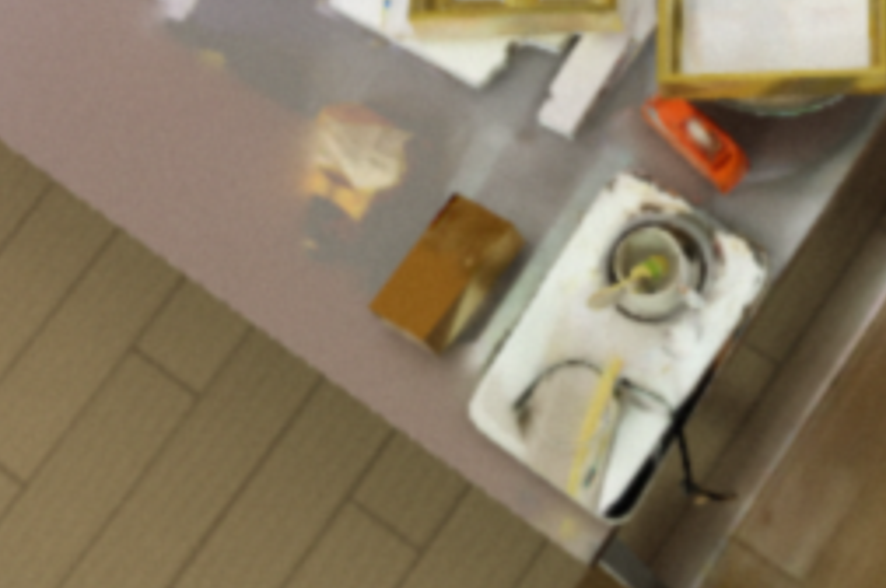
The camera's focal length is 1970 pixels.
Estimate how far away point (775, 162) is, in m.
2.355
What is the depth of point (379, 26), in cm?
246.8
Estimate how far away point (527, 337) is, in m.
2.279
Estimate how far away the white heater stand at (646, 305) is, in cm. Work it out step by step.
Physical size ≈ 35.9 cm
Edge pixels: (540, 475), (706, 210)
Size in the image = √((706 - 540)² + (475 - 210)²) = 313 px
Distance from the camera = focal length · physical size / size in the image = 1970 · 35.9 / 313 = 226.0 cm
